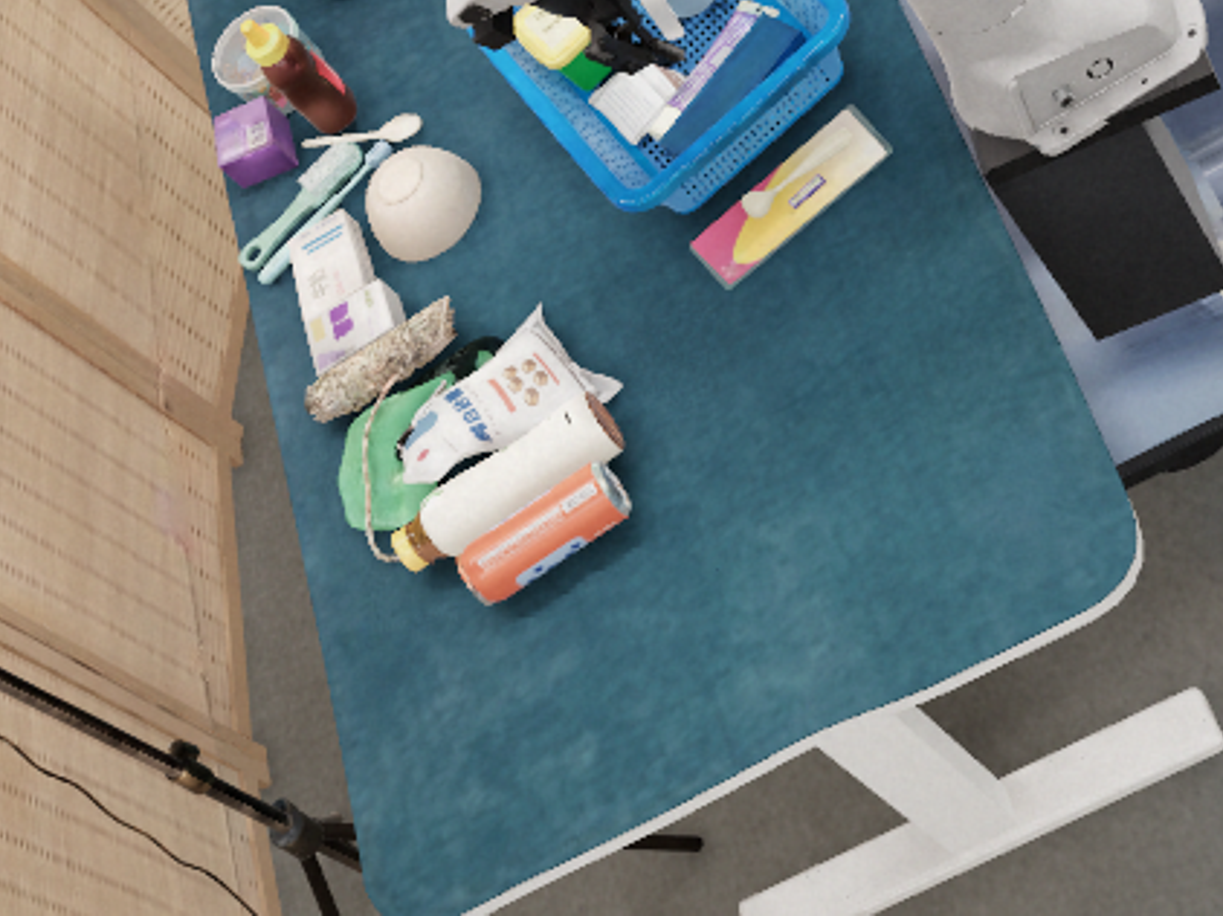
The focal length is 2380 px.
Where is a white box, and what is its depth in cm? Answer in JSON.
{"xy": [328, 279], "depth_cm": 231.4}
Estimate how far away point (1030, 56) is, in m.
1.95
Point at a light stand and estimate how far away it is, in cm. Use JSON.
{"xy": [288, 821], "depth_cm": 242.3}
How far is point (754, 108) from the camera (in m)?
2.08
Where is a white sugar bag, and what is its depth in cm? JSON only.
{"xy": [517, 386], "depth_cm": 213.5}
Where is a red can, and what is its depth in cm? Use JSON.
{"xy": [572, 514], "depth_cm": 202.2}
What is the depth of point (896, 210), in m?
2.08
